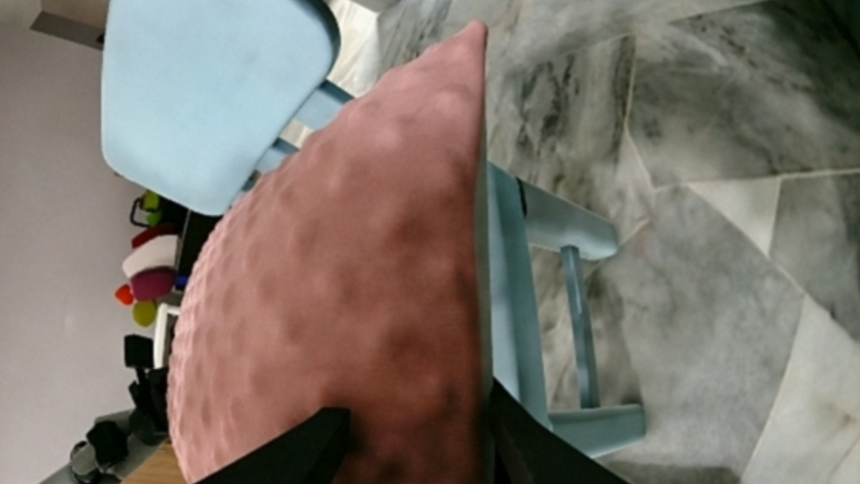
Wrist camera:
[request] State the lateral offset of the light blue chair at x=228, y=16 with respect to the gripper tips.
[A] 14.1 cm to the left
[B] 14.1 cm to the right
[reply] A
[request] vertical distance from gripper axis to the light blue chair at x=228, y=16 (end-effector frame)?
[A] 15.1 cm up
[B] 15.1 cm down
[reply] A
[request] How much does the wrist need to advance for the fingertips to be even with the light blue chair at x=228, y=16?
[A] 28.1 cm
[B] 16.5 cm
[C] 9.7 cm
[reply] B
